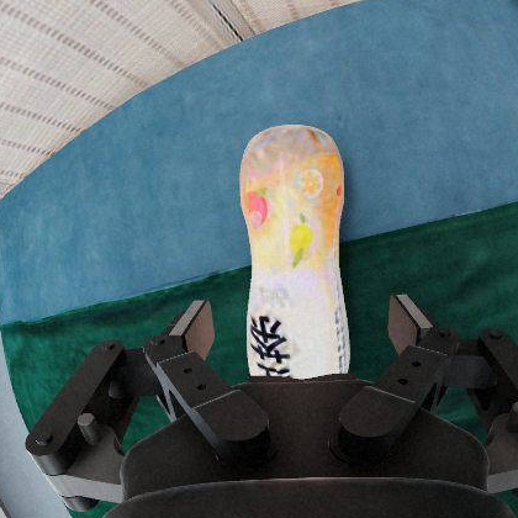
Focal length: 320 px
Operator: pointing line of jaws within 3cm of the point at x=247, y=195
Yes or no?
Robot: no
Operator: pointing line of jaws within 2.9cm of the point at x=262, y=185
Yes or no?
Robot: no
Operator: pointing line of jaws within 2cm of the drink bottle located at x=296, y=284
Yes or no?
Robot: yes
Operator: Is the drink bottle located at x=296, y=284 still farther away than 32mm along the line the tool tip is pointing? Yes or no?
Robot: no
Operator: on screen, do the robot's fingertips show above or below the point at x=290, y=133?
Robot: below
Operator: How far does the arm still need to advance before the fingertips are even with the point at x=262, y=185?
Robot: 3.3cm
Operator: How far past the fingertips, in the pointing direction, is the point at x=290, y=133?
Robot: 4.0cm
